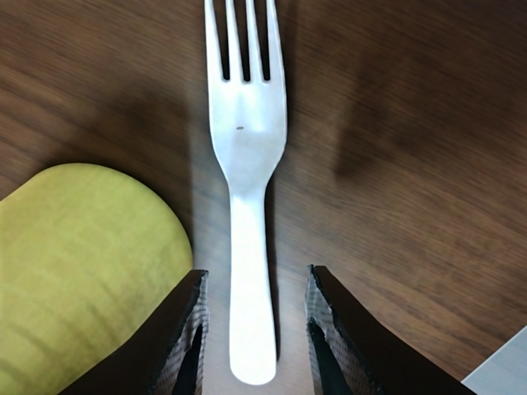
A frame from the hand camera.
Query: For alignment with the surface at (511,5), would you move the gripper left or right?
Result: right
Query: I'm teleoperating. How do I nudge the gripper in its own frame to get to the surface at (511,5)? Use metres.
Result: 0.070 right; 0.069 up; 0.029 forward
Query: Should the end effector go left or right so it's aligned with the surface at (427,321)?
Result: right
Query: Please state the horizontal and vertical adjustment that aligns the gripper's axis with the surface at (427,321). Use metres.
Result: 0.071 right; 0.043 down
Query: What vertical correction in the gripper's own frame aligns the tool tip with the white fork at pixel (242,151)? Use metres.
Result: 0.027 up
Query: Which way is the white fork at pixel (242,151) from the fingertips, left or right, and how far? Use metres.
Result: 0.003 left
